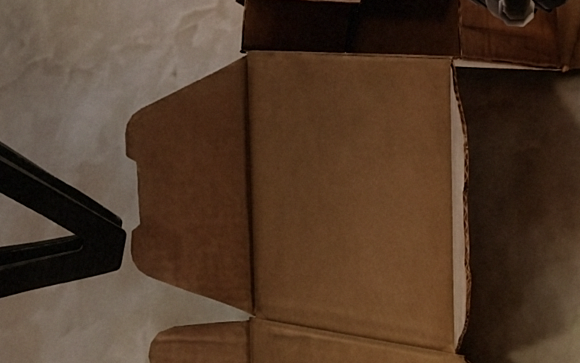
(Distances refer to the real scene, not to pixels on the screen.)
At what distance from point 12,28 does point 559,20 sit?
33.6 centimetres

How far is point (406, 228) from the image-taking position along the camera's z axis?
0.644 meters

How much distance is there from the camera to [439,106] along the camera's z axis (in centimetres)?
62.7

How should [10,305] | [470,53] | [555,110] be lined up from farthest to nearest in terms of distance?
1. [10,305]
2. [555,110]
3. [470,53]

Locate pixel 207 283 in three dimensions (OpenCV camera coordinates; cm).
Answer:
(-3.1, 3.8, 69.9)

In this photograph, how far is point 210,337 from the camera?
712 mm

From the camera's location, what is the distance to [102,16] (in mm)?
865

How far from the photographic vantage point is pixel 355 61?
2.142 ft

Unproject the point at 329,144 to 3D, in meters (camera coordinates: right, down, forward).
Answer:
(0.014, -0.013, 0.666)

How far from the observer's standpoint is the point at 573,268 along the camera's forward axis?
0.652 metres

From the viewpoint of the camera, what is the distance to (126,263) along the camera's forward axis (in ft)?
2.666

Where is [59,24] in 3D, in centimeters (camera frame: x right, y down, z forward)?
(-11.0, -7.5, 88.6)

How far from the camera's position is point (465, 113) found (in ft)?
2.303

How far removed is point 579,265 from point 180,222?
150 mm

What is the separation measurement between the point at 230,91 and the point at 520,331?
0.140 metres

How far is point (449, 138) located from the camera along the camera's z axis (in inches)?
24.66

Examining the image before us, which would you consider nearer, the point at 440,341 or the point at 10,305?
the point at 440,341

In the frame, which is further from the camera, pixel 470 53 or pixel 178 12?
pixel 178 12

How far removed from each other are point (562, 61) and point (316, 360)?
0.464 ft

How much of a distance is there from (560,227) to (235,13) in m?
0.207

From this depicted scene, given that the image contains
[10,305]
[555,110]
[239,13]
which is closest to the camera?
[555,110]

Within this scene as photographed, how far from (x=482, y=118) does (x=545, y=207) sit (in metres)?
0.048

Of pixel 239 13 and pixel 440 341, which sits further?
pixel 239 13
